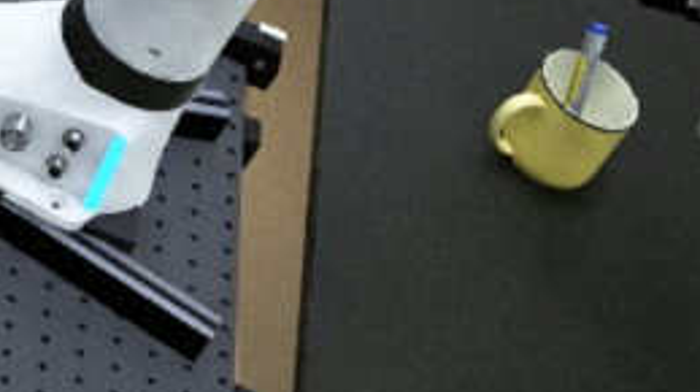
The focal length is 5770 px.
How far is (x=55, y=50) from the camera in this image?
4.350 meters

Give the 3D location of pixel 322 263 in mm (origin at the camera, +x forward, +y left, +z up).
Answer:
(4632, 22, -54)

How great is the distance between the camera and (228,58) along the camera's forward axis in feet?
15.368

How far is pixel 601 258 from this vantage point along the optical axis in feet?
15.810

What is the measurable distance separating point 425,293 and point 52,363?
0.452 meters

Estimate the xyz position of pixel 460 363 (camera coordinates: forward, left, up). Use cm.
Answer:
(463.0, -8.9, -13.4)

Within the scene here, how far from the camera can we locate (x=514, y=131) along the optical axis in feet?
15.857

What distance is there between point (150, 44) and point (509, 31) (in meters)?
0.727

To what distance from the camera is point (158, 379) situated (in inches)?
172.00

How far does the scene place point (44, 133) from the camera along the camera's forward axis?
436.1 centimetres

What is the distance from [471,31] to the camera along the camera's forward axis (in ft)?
16.249

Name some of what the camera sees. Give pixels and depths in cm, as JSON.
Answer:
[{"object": "marker", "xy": [577, 104], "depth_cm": 483.9}, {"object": "yellow cup", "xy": [533, 133], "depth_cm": 481.6}]

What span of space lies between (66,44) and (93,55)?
0.093 ft

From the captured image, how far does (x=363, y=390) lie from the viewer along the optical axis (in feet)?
14.914

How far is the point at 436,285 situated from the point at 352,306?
0.330 feet
